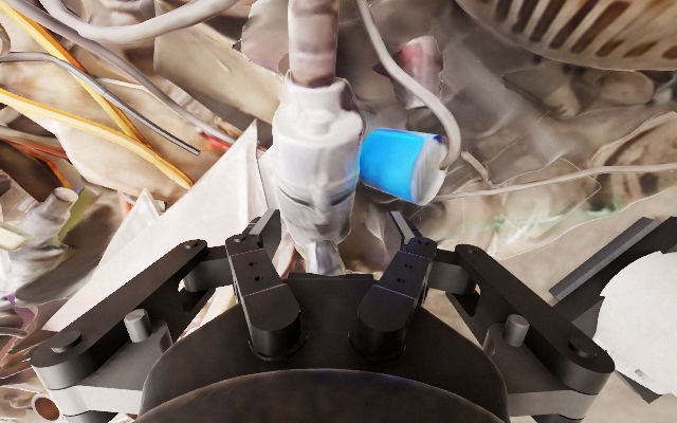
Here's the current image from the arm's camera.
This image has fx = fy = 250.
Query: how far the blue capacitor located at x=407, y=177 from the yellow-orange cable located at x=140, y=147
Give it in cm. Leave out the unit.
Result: 19.3
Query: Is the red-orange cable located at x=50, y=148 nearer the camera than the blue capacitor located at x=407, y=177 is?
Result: No
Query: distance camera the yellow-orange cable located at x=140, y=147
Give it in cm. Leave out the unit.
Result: 17.9
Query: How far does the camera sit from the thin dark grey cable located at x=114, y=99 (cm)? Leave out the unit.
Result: 16.6
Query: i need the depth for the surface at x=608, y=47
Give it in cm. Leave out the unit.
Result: 18.7
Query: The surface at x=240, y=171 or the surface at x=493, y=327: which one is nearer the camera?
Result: surface at x=493, y=327
